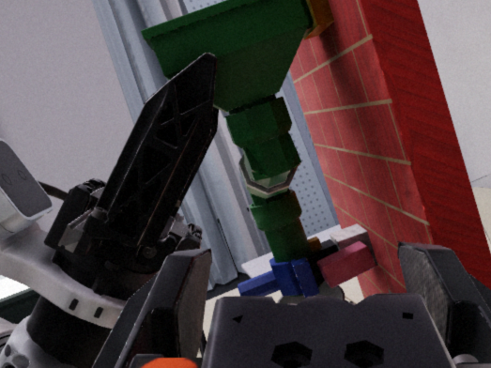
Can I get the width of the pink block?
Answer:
0.7 inches
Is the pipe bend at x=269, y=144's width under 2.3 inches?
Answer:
yes
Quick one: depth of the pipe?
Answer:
12.1 inches
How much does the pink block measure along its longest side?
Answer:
1.2 inches
